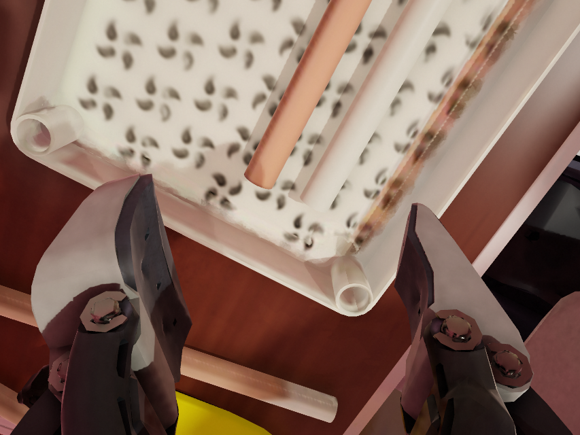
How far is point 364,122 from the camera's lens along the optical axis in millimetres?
190

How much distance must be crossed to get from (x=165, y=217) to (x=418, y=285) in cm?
12.8

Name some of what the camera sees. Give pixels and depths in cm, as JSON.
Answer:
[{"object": "white pipe", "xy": [359, 117], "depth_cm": 19.0}]

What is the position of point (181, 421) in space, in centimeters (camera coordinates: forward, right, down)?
(27.2, -7.0, 13.0)

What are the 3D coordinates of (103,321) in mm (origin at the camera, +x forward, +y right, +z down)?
(73, -33, 18)

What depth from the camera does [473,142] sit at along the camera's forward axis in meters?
0.193

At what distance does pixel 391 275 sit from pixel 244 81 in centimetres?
11.4

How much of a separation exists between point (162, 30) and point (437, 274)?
0.524ft

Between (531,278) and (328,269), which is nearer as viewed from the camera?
(328,269)

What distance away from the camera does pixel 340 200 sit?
0.723ft

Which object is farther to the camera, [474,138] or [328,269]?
[328,269]

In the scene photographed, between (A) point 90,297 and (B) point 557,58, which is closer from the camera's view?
(A) point 90,297

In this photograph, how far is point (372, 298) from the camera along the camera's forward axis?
209mm

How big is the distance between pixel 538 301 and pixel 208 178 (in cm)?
80.7

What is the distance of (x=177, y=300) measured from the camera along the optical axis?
12.3 cm

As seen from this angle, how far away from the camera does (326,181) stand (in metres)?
0.201

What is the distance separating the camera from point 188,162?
21.2 centimetres

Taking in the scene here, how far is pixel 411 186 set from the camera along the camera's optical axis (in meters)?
0.218
